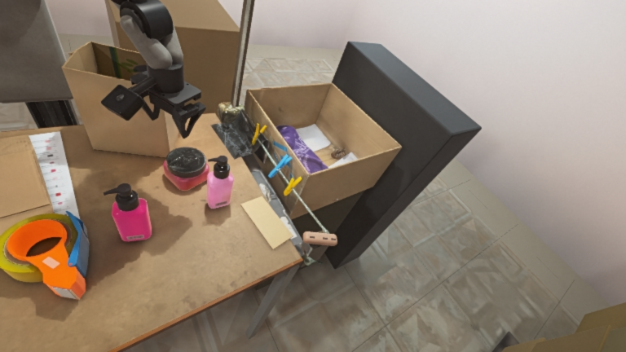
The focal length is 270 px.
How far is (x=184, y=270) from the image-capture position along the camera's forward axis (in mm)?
575

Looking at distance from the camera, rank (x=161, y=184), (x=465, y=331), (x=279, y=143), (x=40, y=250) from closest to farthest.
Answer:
1. (x=40, y=250)
2. (x=161, y=184)
3. (x=279, y=143)
4. (x=465, y=331)

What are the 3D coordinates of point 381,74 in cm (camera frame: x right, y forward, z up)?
(27.8, 110.5, 41.0)

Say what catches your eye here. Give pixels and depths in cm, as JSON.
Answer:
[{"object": "white printed list sheet", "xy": [59, 167], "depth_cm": 63.6}, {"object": "beige rectangular card", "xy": [258, 216], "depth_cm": 71.2}, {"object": "pink power bank", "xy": [326, 237], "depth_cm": 68.2}]

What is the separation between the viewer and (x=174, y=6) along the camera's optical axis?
180.1cm

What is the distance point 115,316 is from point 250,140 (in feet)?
1.830

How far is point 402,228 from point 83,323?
6.483 feet

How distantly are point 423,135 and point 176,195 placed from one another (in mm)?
843

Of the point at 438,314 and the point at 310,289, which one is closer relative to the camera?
the point at 310,289

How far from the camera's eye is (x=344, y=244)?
156.0 cm

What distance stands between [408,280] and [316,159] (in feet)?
4.041

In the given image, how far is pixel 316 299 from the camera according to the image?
1552 mm

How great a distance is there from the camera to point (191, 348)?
1.234m

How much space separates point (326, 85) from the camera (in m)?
1.162

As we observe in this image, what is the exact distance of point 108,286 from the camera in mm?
515

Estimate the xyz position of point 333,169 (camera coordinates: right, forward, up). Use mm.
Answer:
(63, 830, 19)

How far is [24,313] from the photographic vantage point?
45.6 cm

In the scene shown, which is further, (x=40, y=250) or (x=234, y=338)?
(x=234, y=338)
